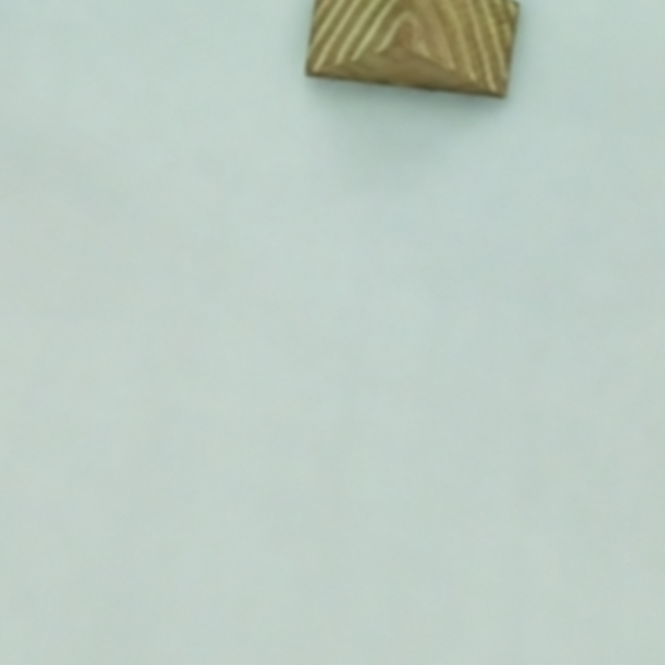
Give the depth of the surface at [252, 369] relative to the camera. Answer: around 710 mm
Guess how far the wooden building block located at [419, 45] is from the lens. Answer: around 710 mm
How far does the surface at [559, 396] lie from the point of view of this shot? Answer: around 704 mm
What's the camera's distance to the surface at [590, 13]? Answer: around 733 mm
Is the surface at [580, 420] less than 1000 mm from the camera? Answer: yes
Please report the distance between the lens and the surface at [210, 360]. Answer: around 711 mm
